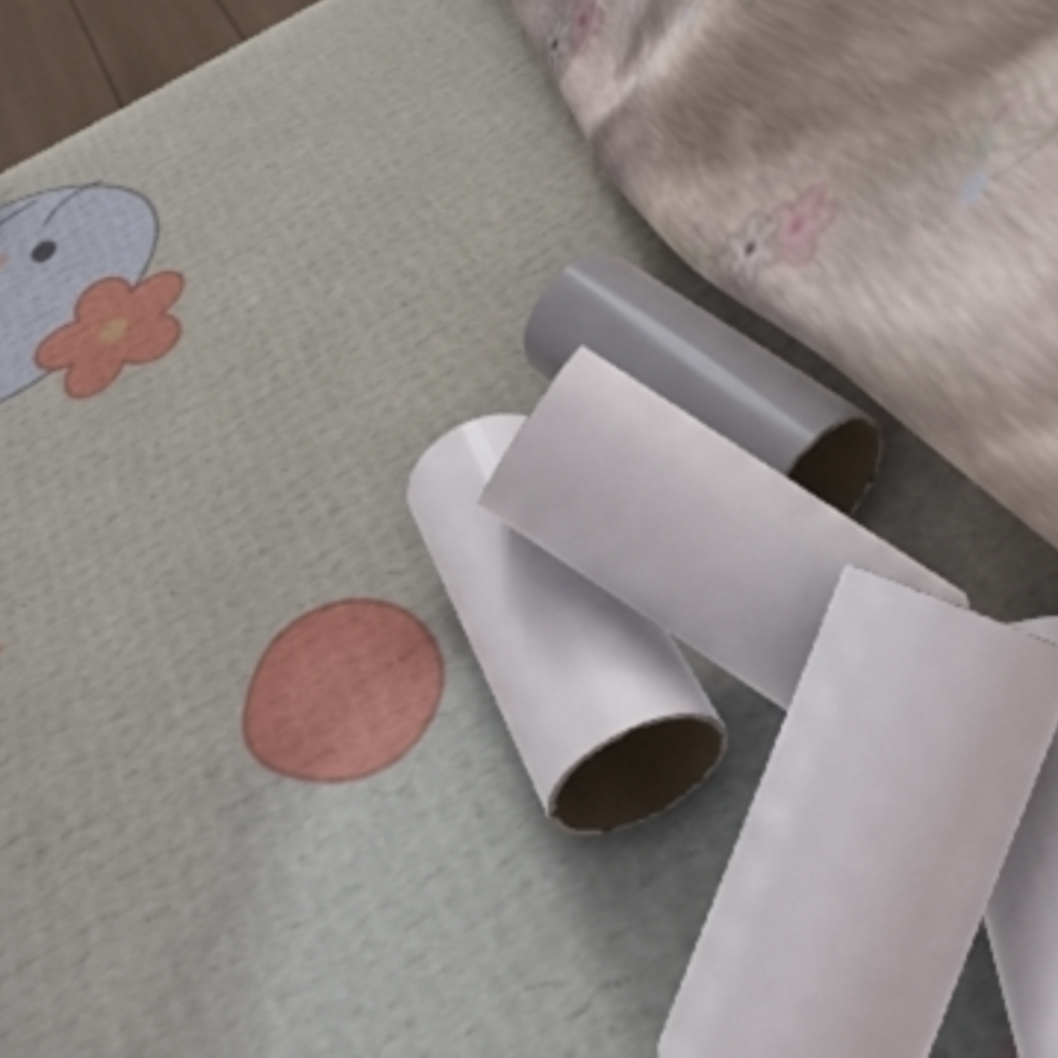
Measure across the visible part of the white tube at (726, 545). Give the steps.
Physical size ≈ 4.2 cm
Edges: (670, 633), (775, 471)
Size in the image = √((775 - 670)² + (633 - 471)²) = 193 px
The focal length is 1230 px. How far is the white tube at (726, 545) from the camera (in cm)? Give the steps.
Distance from the camera = focal length · physical size / size in the image = 1230 · 4.2 / 193 = 26.8 cm
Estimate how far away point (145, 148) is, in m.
0.540
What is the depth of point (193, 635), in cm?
35.9
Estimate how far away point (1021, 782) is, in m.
0.211
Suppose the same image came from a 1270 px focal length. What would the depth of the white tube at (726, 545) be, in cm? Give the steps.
Distance from the camera = focal length · physical size / size in the image = 1270 · 4.2 / 193 = 27.6 cm
